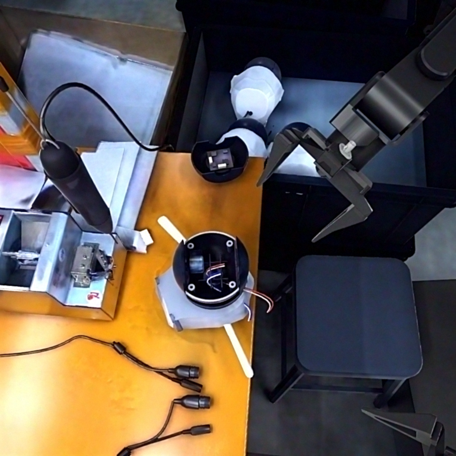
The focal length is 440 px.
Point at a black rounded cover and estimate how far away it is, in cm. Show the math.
Location: (211, 169)
Edges: (192, 165), (248, 156)
Size in pixels = √((248 - 192)² + (165 - 156)²) = 57 px
Real size ≈ 10.2 cm
Depth = focal length · real size / size in pixels = 440 · 10.2 / 57 = 78.7 cm
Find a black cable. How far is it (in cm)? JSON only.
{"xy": [177, 372], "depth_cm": 65.9}
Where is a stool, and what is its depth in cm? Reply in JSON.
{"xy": [363, 301], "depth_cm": 101.9}
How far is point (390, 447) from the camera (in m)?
1.288
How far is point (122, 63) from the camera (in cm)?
122.7
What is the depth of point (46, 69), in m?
1.210
